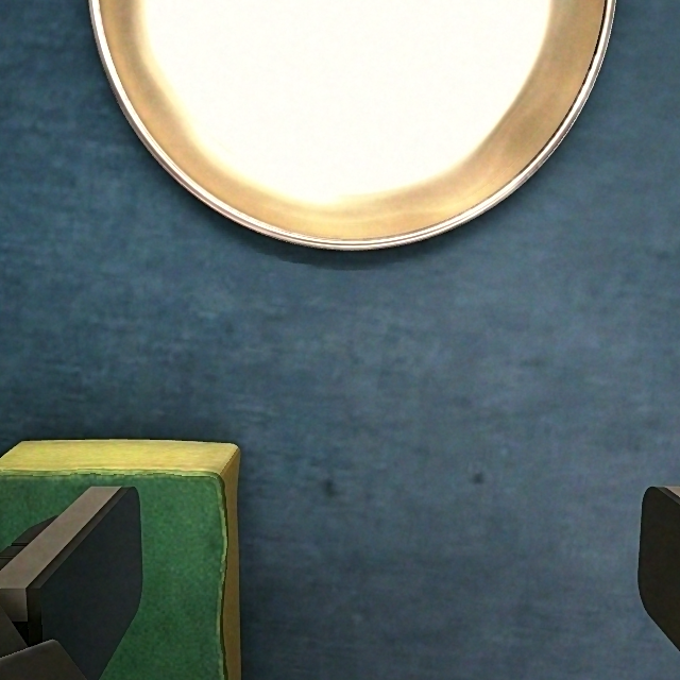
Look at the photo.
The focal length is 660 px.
How far off is the surface at (517, 614) from whoever took this picture? Reply in plain English. -> The distance from the camera to the surface at (517, 614) comes out to 21.1cm.
So which is further, the surface at (666, 580) or the surface at (299, 487)? Reply in plain English. -> Between the surface at (666, 580) and the surface at (299, 487), the more distant from the lens is the surface at (299, 487).
Camera-to-surface at (555, 571) range? Reply in plain English. -> The camera sees the surface at (555, 571) at a depth of 21.0cm.
Looking at this photo, what's the depth of the surface at (220, 91)? Reply in plain English. -> From the lens, the surface at (220, 91) is about 18.9cm away.
How far away does the surface at (160, 616) sit from the point where this was shot? Reply in plain English. -> Along the camera's viewing axis, the surface at (160, 616) is 18.0cm out.
What's the depth of the surface at (334, 10) in this frame? Reply in plain English. -> The surface at (334, 10) is at a depth of 18.7cm.
